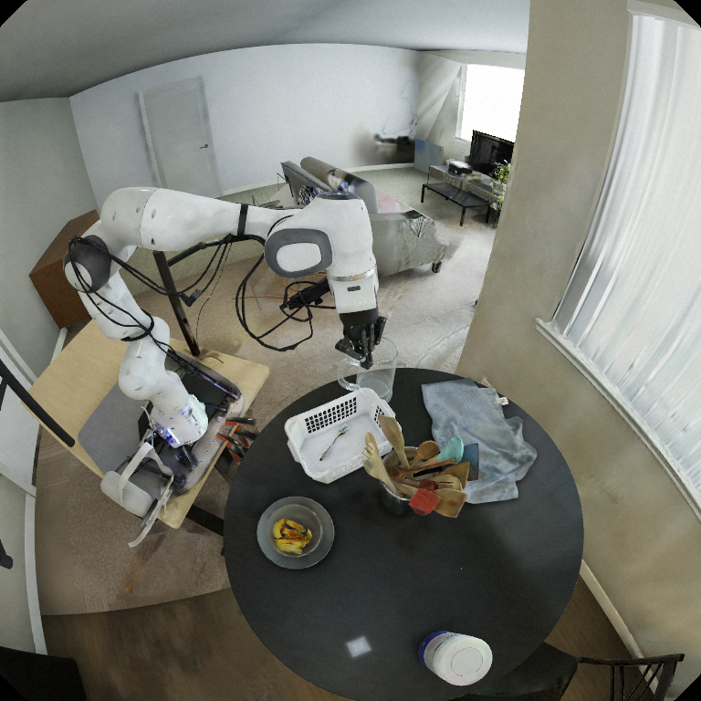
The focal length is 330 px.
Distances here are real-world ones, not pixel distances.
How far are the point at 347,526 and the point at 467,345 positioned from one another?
1221 mm

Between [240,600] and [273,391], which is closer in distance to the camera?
[240,600]

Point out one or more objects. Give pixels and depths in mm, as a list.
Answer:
- clear mug (375,378): 705 mm
- wooden fork (378,471): 671 mm
- flat wooden spatula (448,509): 571 mm
- white basket (347,454): 930 mm
- white blue canister (471,663): 378 mm

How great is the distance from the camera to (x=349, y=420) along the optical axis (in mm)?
1011

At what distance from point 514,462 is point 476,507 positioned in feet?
0.637

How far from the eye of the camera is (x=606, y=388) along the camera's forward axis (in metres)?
0.917

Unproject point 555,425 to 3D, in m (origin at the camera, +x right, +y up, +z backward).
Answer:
(0.901, -0.331, -1.226)

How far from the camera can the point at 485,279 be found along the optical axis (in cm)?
141.0

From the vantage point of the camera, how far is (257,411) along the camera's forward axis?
6.305 feet

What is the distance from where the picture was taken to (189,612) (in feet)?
3.529

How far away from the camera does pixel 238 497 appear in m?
0.825

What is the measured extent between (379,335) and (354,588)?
616 millimetres

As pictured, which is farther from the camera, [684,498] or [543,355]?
[543,355]

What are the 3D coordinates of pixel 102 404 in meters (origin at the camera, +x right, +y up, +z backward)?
(-0.986, -0.216, -1.037)

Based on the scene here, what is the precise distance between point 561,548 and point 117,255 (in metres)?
1.280

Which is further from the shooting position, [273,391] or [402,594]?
[273,391]

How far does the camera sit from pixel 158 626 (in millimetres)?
991

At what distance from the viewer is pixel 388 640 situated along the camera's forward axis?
1.841 ft
